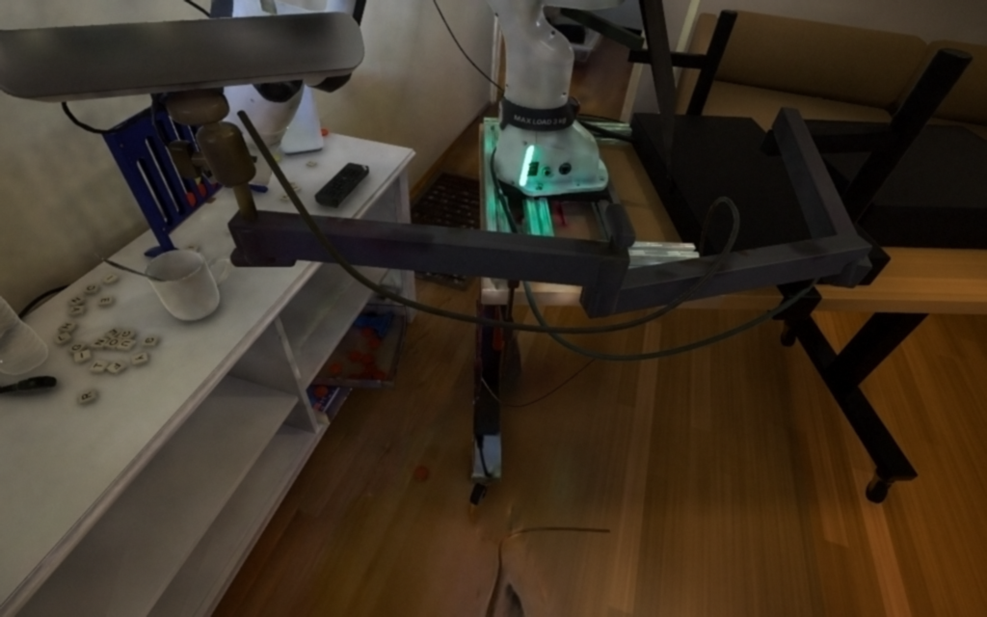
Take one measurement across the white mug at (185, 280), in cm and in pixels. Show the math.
True size ≈ 11.4 cm
Endpoints: (177, 318), (192, 249)
Size in pixels = √((192 − 177)² + (318 − 249)²) = 71 px
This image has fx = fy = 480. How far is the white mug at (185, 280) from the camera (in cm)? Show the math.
Depth = focal length × true size / size in pixels = 480 × 11.4 / 71 = 77.1 cm
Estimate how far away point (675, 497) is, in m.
1.282
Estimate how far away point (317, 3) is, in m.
1.334
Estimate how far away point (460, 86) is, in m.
2.514
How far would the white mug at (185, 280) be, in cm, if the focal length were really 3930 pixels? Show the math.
Depth = focal length × true size / size in pixels = 3930 × 11.4 / 71 = 631.0 cm
